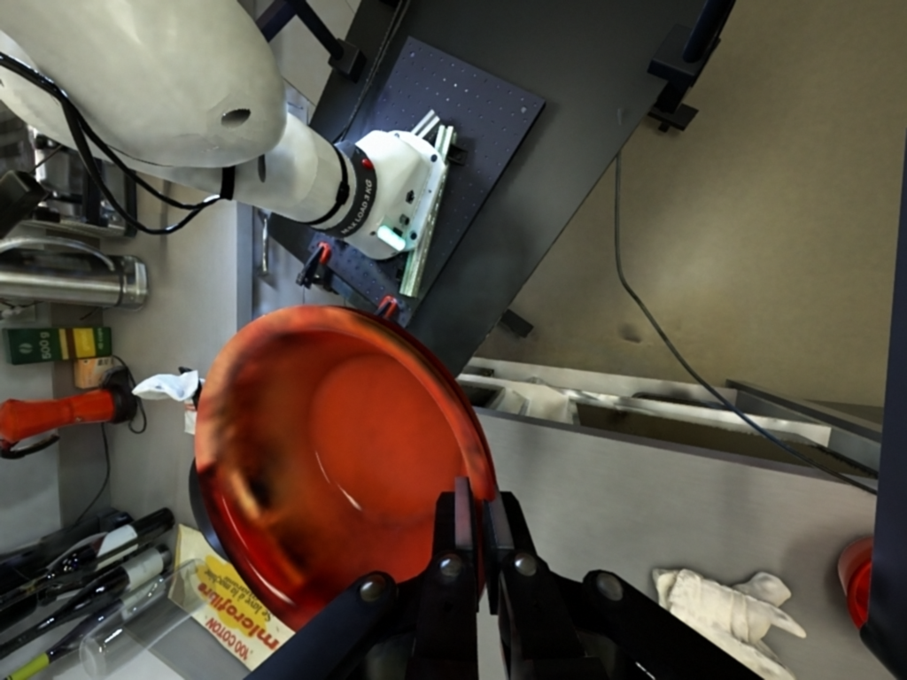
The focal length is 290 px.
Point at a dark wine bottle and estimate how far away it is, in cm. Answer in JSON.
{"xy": [158, 524], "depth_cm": 84.3}
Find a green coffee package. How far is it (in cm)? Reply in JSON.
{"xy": [36, 351], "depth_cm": 80.3}
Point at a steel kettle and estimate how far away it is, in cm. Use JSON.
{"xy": [64, 267], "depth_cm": 71.2}
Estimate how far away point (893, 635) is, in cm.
14.7
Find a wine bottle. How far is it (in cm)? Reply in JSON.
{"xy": [136, 575], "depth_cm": 82.4}
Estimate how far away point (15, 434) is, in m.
0.71
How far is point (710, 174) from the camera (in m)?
1.12
